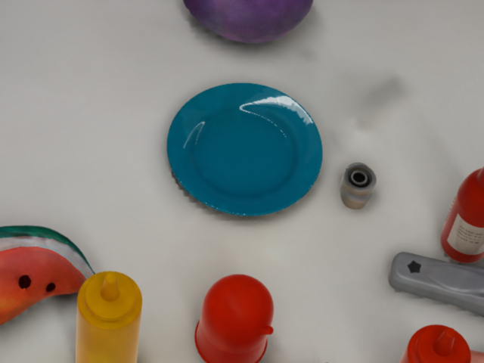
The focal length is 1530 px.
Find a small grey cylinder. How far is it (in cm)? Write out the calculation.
Location: (360, 179)
Opposite edges: (347, 207), (366, 164)
Apparent size = sqrt((366 - 347)**2 + (207 - 164)**2) = 47 px
Physical size ~ 2.9 cm
Depth = focal length * physical size / apparent size = 1530 * 2.9 / 47 = 94.4 cm
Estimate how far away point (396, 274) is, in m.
0.929
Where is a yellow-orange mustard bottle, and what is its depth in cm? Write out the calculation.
Location: (97, 326)
Opposite edges: (76, 316), (140, 318)
Apparent size = sqrt((140 - 76)**2 + (318 - 316)**2) = 64 px
Physical size ~ 3.5 cm
Depth = focal length * physical size / apparent size = 1530 * 3.5 / 64 = 83.7 cm
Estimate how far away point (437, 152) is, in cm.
99.4
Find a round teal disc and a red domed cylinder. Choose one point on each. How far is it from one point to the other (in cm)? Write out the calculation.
Round teal disc: pixel (266, 129), depth ~ 98.7 cm
Red domed cylinder: pixel (240, 305), depth ~ 85.5 cm
Gap in the image plane ~ 10.4 cm
Depth gap = 98.7 - 85.5 = 13.2 cm
Total distance = sqrt(gap in the image plane**2 + depth gap**2) = sqrt(10.4**2 + 13.2**2) = 16.8 cm
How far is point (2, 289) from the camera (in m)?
0.868
